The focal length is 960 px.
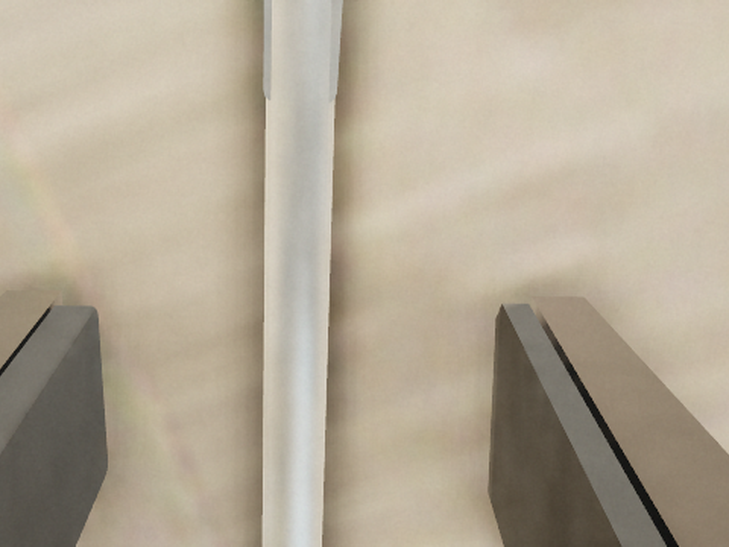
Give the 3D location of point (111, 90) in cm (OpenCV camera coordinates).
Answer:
(-2.1, -1.5, 7.9)

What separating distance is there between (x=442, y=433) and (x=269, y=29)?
0.132 ft

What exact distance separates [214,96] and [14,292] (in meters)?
0.023

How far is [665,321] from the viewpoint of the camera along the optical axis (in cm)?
8.7

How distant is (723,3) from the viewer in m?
0.079

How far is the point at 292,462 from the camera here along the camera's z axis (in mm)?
82

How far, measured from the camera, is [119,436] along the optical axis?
0.089 m

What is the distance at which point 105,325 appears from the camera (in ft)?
0.280

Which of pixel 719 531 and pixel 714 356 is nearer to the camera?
pixel 719 531

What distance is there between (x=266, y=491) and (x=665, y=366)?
38 mm

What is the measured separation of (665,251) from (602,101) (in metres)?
0.015

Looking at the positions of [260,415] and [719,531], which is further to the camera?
[260,415]

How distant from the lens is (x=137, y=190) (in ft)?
0.269

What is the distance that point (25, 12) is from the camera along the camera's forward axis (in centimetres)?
7.7

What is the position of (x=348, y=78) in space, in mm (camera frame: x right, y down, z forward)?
(-1, -16, 80)

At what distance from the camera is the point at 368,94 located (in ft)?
0.263
